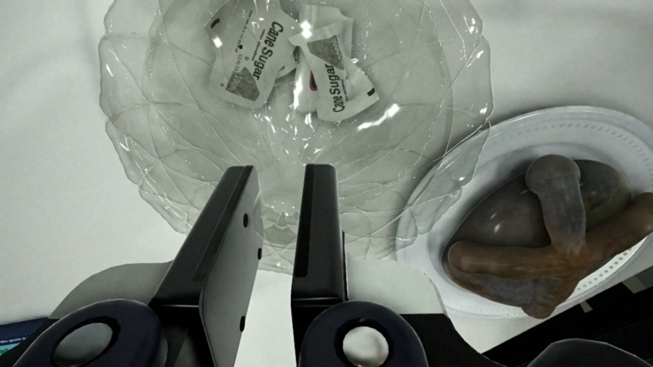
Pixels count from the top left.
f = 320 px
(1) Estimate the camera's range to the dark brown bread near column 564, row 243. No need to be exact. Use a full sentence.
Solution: The dark brown bread near column 564, row 243 sits 19 centimeters from the camera.
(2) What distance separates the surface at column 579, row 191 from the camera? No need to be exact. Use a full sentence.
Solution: In this image, the depth of the surface at column 579, row 191 is roughly 19 centimeters.
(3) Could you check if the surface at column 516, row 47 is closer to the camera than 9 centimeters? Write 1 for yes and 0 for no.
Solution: 0
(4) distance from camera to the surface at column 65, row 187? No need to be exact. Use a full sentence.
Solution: The distance between the lens and the surface at column 65, row 187 is 22 centimeters.
